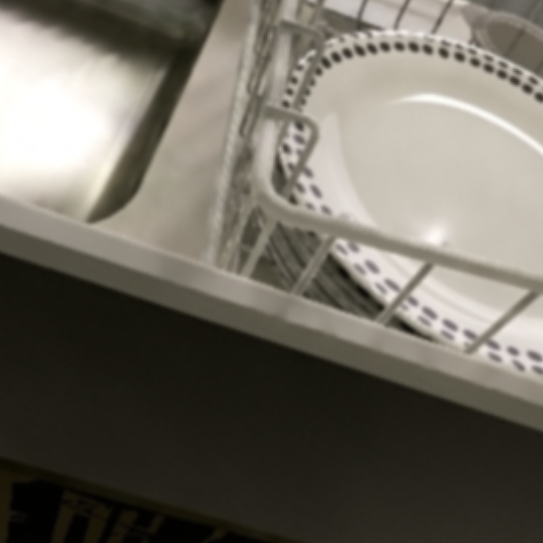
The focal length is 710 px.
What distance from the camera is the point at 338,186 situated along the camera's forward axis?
0.367 metres

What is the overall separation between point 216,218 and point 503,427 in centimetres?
14.7

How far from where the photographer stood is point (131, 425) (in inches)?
10.70

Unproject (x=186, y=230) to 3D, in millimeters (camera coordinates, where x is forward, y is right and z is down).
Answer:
(415, -49, -25)

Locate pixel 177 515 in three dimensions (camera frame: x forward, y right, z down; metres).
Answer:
(0.369, -0.046, 0.121)

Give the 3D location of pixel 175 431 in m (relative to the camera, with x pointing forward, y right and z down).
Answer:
(0.269, -0.034, 0.058)

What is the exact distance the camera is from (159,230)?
410 millimetres

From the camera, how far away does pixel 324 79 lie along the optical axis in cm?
40.7

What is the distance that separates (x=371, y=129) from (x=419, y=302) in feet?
0.429

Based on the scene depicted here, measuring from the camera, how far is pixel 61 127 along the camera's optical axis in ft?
2.031

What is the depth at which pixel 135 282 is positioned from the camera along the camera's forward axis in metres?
0.207

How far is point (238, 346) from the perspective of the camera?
0.706ft

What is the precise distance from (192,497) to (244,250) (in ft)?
0.479

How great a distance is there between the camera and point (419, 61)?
0.455 meters

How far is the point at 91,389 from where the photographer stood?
255mm

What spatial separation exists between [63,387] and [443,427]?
13.2 cm
